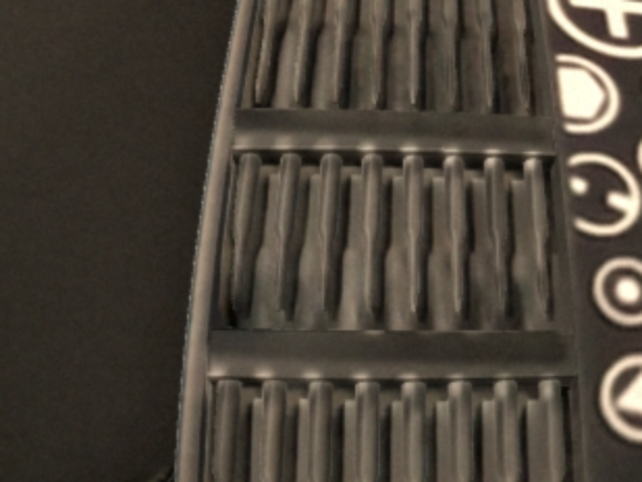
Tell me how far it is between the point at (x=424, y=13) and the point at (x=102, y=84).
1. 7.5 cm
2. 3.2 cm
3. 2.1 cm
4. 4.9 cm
1. 7.5 cm
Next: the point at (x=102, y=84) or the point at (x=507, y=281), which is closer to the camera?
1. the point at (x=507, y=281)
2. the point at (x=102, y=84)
1. the point at (x=507, y=281)
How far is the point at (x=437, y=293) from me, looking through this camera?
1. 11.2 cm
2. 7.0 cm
1. 11.2 cm
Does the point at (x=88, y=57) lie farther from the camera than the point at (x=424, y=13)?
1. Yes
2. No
1. Yes
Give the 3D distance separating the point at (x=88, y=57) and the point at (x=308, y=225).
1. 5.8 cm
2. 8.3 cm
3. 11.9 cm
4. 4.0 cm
2. 8.3 cm
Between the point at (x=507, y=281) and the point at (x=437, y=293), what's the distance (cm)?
1.2 cm
